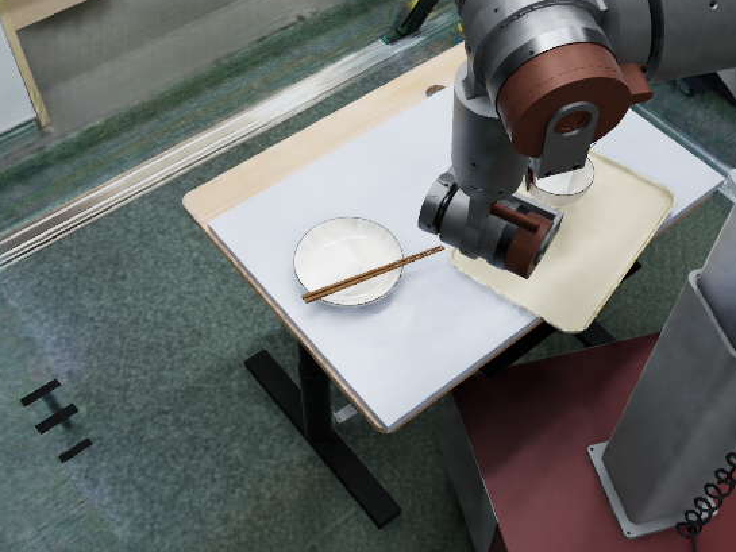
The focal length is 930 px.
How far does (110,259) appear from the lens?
2.350 meters

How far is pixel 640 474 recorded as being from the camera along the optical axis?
1522 mm

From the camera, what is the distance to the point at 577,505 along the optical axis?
64.74 inches

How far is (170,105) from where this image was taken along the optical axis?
2676mm

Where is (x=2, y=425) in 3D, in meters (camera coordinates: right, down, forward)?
(-0.809, 0.331, 2.078)

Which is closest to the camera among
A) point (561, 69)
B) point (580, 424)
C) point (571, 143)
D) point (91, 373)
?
point (561, 69)

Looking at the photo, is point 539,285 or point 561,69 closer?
point 561,69

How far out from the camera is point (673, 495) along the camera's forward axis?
5.025 feet

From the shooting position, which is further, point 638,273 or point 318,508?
point 638,273

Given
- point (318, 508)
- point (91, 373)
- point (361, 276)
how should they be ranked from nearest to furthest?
point (361, 276) < point (318, 508) < point (91, 373)

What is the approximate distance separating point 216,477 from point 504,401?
26.00 inches

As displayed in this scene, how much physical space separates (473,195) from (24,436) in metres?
1.453

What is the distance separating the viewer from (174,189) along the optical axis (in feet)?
8.165

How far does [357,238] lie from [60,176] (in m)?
1.233

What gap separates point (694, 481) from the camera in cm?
149.9

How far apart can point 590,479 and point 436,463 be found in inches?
17.27

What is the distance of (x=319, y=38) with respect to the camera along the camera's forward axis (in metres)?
2.855

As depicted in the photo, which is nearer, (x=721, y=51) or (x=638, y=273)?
(x=721, y=51)

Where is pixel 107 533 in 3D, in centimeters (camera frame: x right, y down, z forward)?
(-53.6, 53.1, 193.5)

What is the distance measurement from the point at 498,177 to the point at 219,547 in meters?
1.260

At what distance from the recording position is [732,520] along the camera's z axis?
163.0cm

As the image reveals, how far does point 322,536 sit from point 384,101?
35.29 inches

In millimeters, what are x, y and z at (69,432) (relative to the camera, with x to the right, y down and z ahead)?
(-657, 345, 2069)
